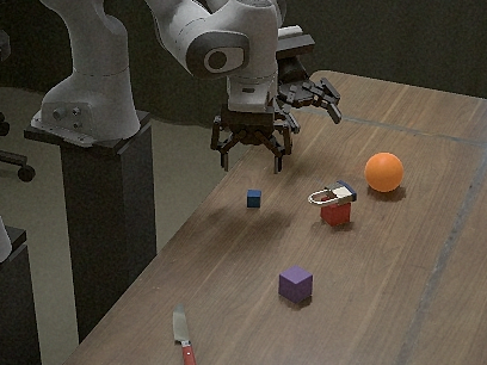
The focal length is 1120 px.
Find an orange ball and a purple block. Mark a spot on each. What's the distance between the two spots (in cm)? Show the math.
Orange ball: pixel (380, 177), depth ≈ 211.3 cm
Purple block: pixel (296, 290), depth ≈ 182.6 cm
Offset across the image ≈ 25.3 cm
Depth offset = 211.3 − 182.6 = 28.7 cm
Straight-line distance = √(offset across the image² + depth offset²) = √(25.3² + 28.7²) = 38.3 cm
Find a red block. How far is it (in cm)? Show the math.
Position in the image: (333, 212)
Edge pixels: (320, 216), (349, 213)
Size in the image = √((349 − 320)² + (216 − 213)²) = 29 px
Physical size ≈ 5.6 cm
Depth = focal length × physical size / size in the image = 1120 × 5.6 / 29 = 216.3 cm
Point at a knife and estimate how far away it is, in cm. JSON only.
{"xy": [180, 319], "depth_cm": 179.2}
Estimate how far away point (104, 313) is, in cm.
249.8
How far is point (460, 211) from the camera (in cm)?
210.6
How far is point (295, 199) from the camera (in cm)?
212.3
